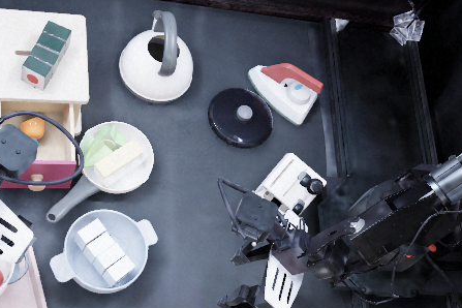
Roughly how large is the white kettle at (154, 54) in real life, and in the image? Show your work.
Actual size ≈ 11.8 cm
Opposite edges: (133, 37), (190, 84)
Size in the image = √((190 - 133)² + (84 - 37)²) = 74 px
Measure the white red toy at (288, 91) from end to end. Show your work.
Actual size ≈ 12.0 cm
Opposite edges: (252, 68), (312, 106)
Size in the image = √((312 - 252)² + (106 - 68)²) = 71 px
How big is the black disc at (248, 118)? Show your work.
Actual size ≈ 11.2 cm
Opposite edges: (208, 118), (272, 118)
Size in the image = 272 - 208 = 64 px
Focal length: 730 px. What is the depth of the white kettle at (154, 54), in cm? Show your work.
Distance from the camera = focal length × actual size / size in the image = 730 × 11.8 / 74 = 116.4 cm
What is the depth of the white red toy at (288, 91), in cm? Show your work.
Distance from the camera = focal length × actual size / size in the image = 730 × 12.0 / 71 = 123.4 cm
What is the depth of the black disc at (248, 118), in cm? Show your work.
Distance from the camera = focal length × actual size / size in the image = 730 × 11.2 / 64 = 127.7 cm
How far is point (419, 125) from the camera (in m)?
1.31
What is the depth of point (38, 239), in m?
1.07
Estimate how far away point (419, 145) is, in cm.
129.7
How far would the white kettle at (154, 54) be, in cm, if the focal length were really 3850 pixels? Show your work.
Distance from the camera = focal length × actual size / size in the image = 3850 × 11.8 / 74 = 613.9 cm
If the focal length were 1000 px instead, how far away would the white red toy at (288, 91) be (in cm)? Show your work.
Distance from the camera = focal length × actual size / size in the image = 1000 × 12.0 / 71 = 169.0 cm
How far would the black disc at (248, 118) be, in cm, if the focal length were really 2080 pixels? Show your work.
Distance from the camera = focal length × actual size / size in the image = 2080 × 11.2 / 64 = 364.0 cm
